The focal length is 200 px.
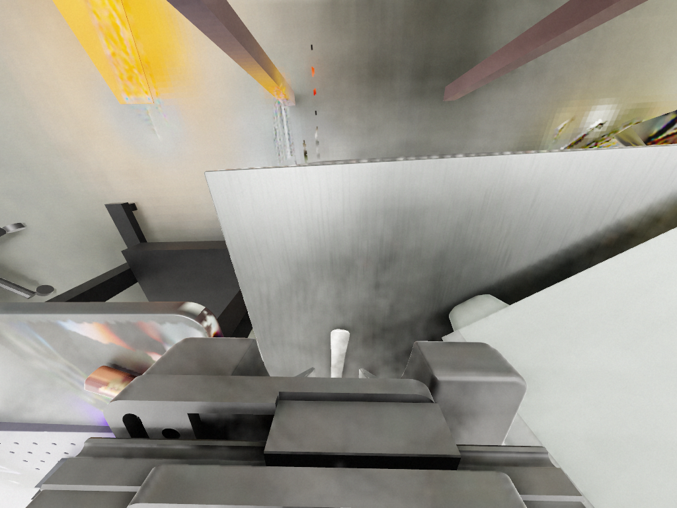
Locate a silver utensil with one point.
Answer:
(339, 335)

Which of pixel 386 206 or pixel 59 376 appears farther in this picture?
pixel 59 376

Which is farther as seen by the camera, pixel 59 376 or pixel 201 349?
pixel 59 376

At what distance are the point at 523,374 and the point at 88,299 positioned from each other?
1.149 metres

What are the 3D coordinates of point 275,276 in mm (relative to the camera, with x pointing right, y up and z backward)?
(-50, -18, -157)

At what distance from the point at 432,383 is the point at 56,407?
1.396ft

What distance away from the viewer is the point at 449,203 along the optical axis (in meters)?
0.130

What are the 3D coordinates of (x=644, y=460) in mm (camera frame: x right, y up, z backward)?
(104, -70, -68)

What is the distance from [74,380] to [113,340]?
9.6 centimetres

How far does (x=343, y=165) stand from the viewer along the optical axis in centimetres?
12.1

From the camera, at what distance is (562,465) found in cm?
7.7

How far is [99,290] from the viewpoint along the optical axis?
0.734 m

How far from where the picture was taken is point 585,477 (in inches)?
2.86

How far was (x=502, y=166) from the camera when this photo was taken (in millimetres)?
120

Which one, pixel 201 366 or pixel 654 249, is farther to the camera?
pixel 654 249

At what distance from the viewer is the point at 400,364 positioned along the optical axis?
199 mm

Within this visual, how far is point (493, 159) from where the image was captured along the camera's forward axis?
4.65 inches

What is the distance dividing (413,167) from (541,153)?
0.241 feet
